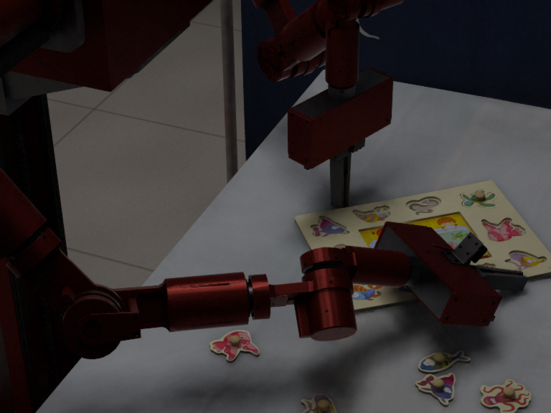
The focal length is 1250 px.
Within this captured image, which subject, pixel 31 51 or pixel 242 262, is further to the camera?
pixel 242 262

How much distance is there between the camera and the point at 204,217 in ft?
5.724

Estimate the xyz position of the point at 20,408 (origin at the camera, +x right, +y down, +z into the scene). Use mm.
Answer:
(-409, 324, 2009)

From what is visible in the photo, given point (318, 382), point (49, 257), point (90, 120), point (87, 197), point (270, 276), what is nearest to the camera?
point (49, 257)

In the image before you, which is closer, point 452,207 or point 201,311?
point 201,311

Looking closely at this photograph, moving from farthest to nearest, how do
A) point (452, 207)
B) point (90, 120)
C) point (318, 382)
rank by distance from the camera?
point (90, 120), point (452, 207), point (318, 382)

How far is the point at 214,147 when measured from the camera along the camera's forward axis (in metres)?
3.317

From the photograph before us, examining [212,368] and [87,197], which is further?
[87,197]

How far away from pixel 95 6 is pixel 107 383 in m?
0.437

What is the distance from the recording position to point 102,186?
3167 mm

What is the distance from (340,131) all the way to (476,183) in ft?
0.826

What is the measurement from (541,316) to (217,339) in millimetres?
403

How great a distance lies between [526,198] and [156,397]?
639mm

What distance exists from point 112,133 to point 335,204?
171.9cm

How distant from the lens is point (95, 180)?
10.465 ft

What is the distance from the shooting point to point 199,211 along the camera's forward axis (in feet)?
10.071

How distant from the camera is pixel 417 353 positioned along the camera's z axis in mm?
1502

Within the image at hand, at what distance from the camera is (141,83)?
361.3cm

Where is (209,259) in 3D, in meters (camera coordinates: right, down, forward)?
(-0.087, 0.071, 1.663)

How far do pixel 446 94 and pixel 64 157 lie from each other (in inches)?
59.25

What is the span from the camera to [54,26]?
1398 mm

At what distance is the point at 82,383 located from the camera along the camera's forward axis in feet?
4.806

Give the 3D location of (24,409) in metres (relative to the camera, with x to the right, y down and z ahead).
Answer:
(-0.403, 0.326, 2.007)
